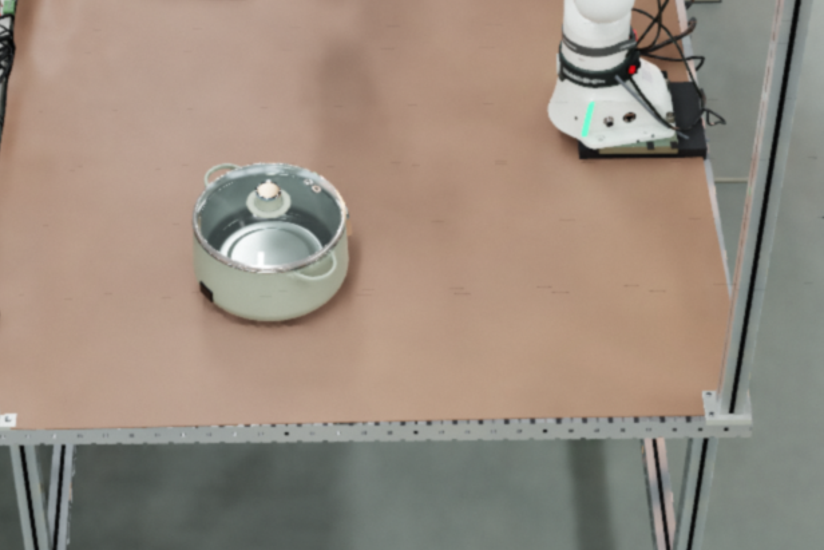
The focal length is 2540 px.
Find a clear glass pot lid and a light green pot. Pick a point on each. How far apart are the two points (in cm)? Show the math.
Clear glass pot lid: at (268, 206), depth ≈ 400.4 cm
Light green pot: at (304, 291), depth ≈ 400.9 cm
Gap across the image ≈ 14.4 cm
Depth gap = 400.9 − 400.4 = 0.5 cm
Distance = √(gap across the image² + depth gap²) = √(14.4² + 0.5²) = 14.4 cm
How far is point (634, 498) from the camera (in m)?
4.764
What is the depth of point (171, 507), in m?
4.762
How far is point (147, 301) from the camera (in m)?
4.101
